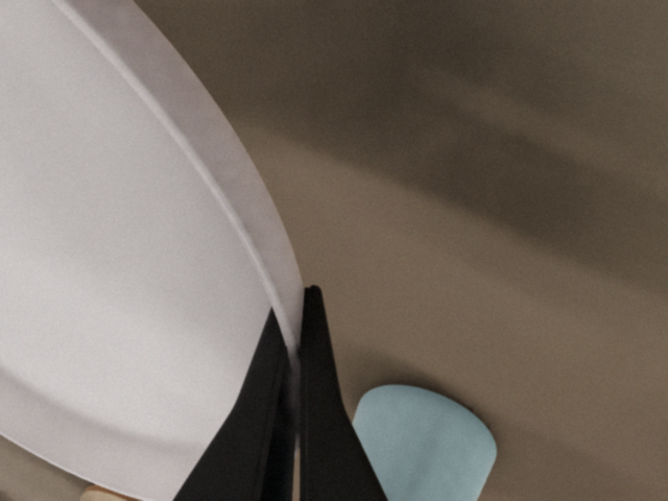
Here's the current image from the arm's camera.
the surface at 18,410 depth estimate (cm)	22.5
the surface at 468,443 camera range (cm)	31.5
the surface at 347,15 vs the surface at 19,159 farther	surface at 347,15
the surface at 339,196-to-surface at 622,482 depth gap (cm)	4.2
